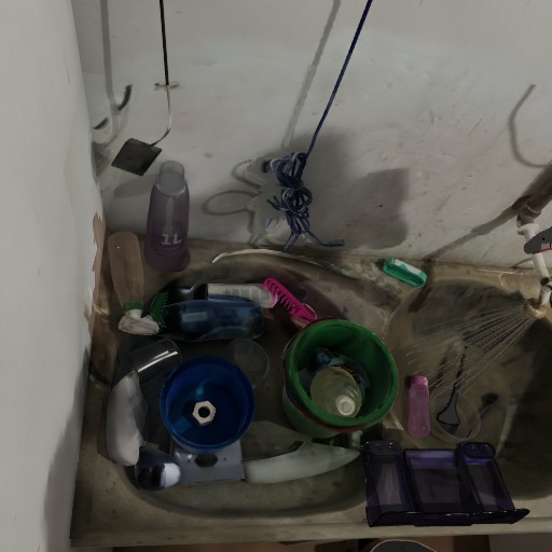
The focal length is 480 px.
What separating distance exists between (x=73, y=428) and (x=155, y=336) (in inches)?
12.03

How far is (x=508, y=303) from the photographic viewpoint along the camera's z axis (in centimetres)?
120.4

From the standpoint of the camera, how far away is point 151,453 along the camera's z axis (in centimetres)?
82.9

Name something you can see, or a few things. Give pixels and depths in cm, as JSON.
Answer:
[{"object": "dark purple plastic tray", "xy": [473, 480], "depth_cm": 87.6}, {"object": "clear spray bottle", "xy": [127, 256], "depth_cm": 94.3}, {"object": "blue plastic basin", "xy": [220, 381], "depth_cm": 92.8}, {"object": "green bucket", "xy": [301, 409], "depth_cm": 81.0}]

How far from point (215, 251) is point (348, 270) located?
309 mm

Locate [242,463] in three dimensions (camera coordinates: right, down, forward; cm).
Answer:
(-6.2, 34.3, 88.4)

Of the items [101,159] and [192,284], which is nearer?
[101,159]

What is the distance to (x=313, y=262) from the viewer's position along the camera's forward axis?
109.3cm

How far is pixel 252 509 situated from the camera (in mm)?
870

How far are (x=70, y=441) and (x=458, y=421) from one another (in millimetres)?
908

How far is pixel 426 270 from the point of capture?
1160 millimetres

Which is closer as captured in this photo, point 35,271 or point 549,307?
point 35,271

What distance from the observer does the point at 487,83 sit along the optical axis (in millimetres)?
732

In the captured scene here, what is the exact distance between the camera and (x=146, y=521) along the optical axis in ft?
2.532

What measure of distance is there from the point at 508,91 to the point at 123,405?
81.2 centimetres

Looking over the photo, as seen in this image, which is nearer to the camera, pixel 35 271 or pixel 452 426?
pixel 35 271

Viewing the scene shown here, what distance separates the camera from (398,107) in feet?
2.517

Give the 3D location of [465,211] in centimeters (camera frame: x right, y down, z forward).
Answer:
(39.7, -13.4, 101.0)
